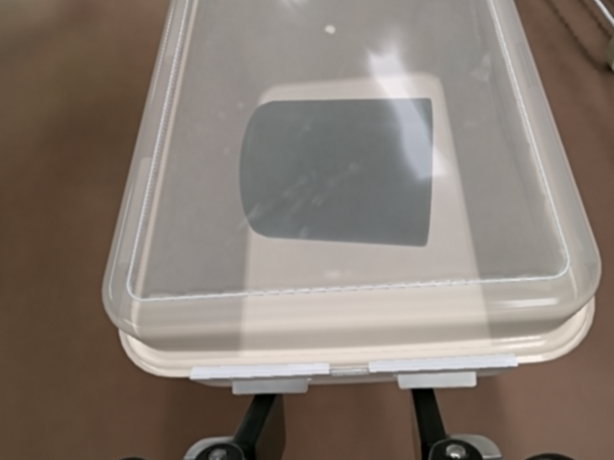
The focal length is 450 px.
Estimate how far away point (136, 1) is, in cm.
40.8
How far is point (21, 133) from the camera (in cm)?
34.0
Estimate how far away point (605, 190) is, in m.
0.267
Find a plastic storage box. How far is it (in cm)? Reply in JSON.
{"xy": [390, 151], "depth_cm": 13.5}
